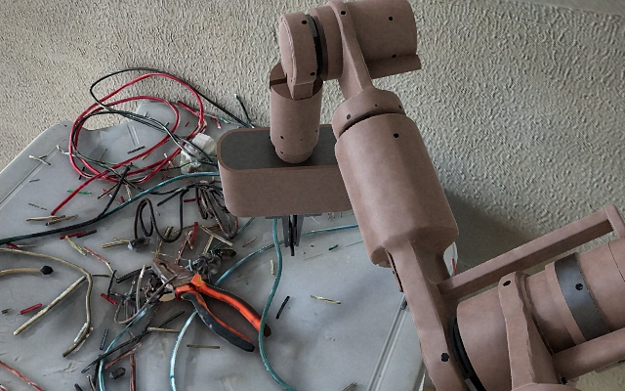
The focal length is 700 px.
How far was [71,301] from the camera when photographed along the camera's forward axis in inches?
35.86

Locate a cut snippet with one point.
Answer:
(177, 261)

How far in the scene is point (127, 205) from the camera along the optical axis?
103.2 centimetres

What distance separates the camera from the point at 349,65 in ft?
1.768

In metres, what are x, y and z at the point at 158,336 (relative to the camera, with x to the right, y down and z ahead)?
(-0.193, 0.177, 0.878)

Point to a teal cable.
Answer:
(264, 318)

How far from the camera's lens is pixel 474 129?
3.311 ft

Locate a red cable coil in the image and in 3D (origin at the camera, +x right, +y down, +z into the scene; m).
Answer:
(126, 85), at (-0.308, -0.182, 1.158)

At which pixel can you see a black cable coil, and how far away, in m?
(123, 114), 1.119 m

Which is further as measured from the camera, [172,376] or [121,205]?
[121,205]

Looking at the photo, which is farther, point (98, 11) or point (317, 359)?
point (98, 11)

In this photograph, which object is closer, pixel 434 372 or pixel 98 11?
pixel 434 372

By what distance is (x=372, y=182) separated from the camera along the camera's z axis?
48.5 cm

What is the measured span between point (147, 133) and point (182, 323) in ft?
1.245

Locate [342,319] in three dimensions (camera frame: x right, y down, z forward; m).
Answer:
(0.038, 0.160, 0.905)

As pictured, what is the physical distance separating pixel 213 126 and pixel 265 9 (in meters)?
0.241

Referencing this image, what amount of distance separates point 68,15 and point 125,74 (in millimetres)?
130

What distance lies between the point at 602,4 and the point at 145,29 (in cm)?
67.5

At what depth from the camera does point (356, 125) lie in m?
0.505

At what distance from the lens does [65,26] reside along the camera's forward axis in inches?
46.34

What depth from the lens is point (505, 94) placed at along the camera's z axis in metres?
0.951
